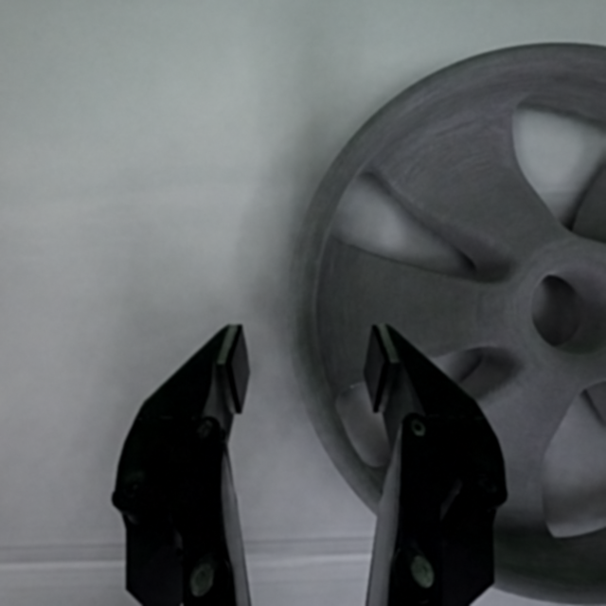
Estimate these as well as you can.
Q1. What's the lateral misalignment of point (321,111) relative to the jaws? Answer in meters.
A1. right: 0.011 metres

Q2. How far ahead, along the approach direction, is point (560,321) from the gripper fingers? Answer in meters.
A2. ~0.060 metres

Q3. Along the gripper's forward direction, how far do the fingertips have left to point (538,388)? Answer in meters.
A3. ~0.006 metres

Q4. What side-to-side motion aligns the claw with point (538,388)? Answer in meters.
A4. right: 0.117 metres

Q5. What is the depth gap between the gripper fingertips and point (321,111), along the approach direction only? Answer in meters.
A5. ~0.144 metres

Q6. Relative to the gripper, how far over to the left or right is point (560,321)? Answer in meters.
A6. right: 0.169 metres

